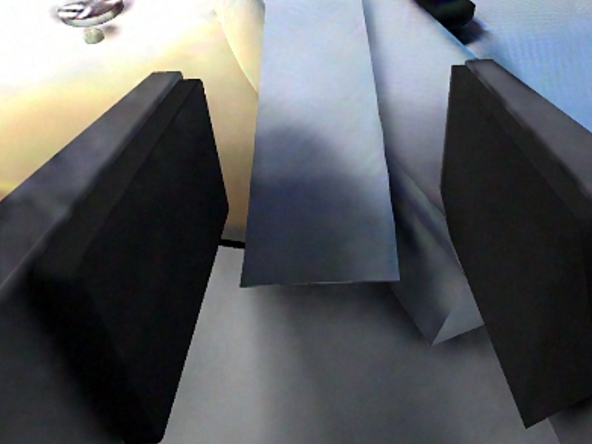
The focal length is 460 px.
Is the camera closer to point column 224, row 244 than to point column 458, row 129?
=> No
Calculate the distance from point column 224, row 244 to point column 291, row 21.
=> About 51 millimetres
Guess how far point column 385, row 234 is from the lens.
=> About 68 millimetres
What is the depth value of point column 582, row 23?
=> About 103 millimetres
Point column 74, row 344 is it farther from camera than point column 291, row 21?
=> No
